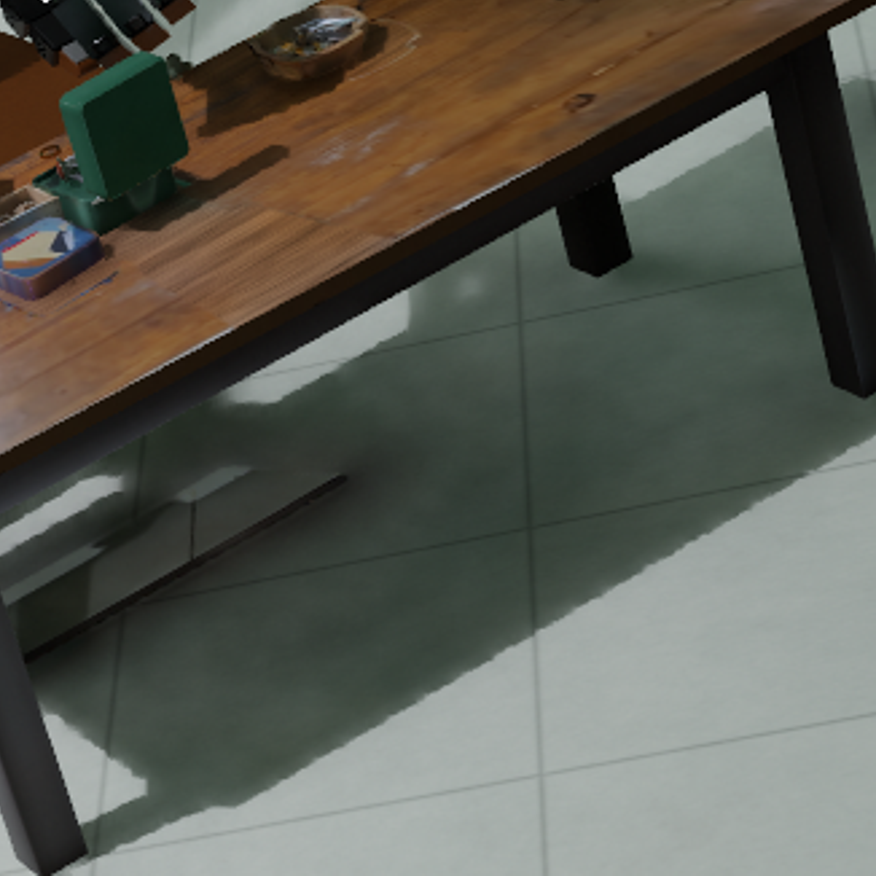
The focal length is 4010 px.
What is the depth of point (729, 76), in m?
3.621
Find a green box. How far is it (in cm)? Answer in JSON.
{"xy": [141, 127], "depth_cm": 361.3}
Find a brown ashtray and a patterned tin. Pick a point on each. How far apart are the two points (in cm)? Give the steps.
Brown ashtray: at (347, 49), depth ≈ 382.8 cm
Patterned tin: at (55, 259), depth ≈ 359.7 cm
Gap in the image plane ≈ 34.2 cm
Depth gap = 382.8 - 359.7 = 23.1 cm
Straight-line distance = sqrt(gap in the image plane^2 + depth gap^2) = sqrt(34.2^2 + 23.1^2) = 41.3 cm
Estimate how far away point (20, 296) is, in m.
3.597
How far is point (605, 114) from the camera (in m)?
3.597
